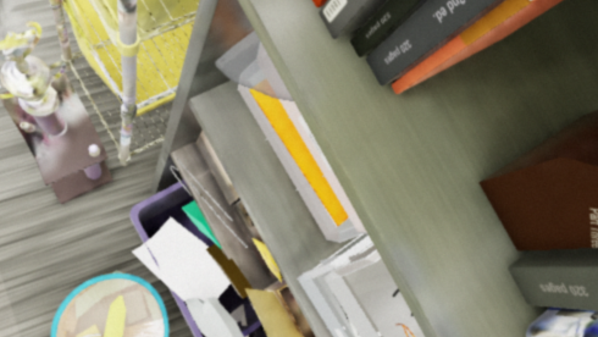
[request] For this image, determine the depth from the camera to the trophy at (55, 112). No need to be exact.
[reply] 1.3 metres
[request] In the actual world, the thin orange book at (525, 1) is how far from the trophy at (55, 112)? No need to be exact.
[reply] 1.1 metres
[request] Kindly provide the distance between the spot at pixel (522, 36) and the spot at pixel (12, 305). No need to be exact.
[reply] 1.6 metres
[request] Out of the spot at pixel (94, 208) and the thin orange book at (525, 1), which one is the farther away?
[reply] The spot at pixel (94, 208)
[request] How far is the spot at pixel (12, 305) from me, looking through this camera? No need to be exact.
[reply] 1.7 metres
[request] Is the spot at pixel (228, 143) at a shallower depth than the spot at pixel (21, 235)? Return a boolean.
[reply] True
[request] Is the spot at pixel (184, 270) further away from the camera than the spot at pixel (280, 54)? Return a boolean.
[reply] True
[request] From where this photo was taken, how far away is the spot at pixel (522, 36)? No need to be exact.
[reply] 0.6 metres
